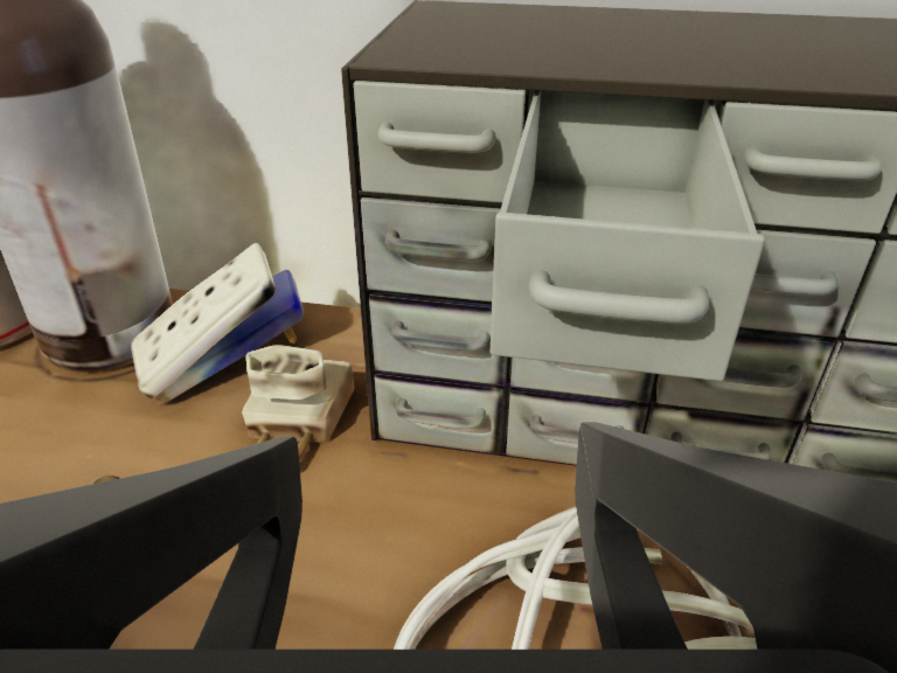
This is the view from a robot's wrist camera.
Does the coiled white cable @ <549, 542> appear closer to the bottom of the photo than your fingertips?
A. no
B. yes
B. yes
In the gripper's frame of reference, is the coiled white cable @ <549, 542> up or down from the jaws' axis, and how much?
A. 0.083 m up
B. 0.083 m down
B. 0.083 m down
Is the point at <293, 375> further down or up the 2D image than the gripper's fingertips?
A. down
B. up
B. up
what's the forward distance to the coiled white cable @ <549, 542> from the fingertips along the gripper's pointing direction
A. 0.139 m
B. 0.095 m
B. 0.095 m
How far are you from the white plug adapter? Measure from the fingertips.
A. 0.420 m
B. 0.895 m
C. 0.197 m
C. 0.197 m
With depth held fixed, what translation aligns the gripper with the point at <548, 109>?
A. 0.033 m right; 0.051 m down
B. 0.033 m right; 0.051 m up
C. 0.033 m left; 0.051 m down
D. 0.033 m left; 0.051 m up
B. 0.033 m right; 0.051 m up
